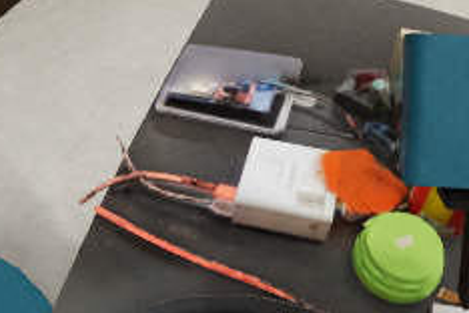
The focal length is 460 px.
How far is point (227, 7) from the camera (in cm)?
70.0
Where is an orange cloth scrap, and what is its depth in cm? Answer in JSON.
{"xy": [375, 189], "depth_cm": 40.9}
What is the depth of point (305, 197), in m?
0.40
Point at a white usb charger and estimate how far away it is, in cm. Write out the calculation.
Position in the image: (265, 187)
Endpoints: (240, 178), (334, 197)
Apparent size = √((334 − 240)² + (197 − 178)²) = 96 px
True size ≈ 8.5 cm
Distance from the camera = focal length × true size ÷ apparent size = 460 × 8.5 ÷ 96 = 40.7 cm
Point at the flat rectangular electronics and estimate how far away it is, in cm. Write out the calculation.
Position in the image: (197, 77)
Endpoints: (170, 73), (292, 97)
Apparent size = √((292 − 170)² + (97 − 73)²) = 124 px
True size ≈ 15.1 cm
Distance from the camera = focal length × true size ÷ apparent size = 460 × 15.1 ÷ 124 = 56.0 cm
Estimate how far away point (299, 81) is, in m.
0.57
